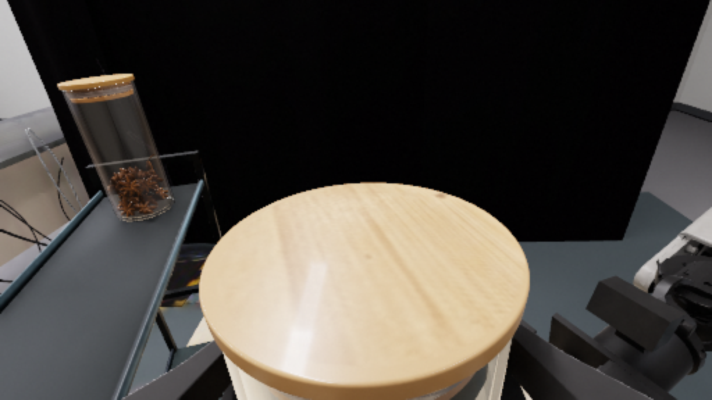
(1) Of the tall clear glass jar near <124, 184> and the point at <123, 313>, which one is farther from the camera? Answer in a sentence.
Solution: The tall clear glass jar near <124, 184> is farther.
(2) The point at <366, 107> is less than 2 metres from camera, true? Reply YES or NO.
Solution: YES
(3) How far off is the tall clear glass jar near <124, 184> from the point at <257, 72> in m? No need to be exact. Tell me briefly.
Solution: Around 1.2 metres.
(4) depth of the point at <511, 161>
(Unit: m) No need to be exact. Answer in a sentence.
Solution: The depth is 1.8 metres.
(5) What's the distance to the point at <257, 72> from the camera position in m? No need to be exact. Answer in a sentence.
Solution: The camera is 1.5 metres from the point at <257, 72>.
(6) Which is closer: the point at <259, 159>, the point at <253, 53>? Answer in a sentence.
Solution: The point at <253, 53> is nearer the lens.
(7) How far into the scene is the point at <638, 86>, counting from the camera in m? No need to be exact. Tell me briefly.
Solution: Depth: 1.6 metres.
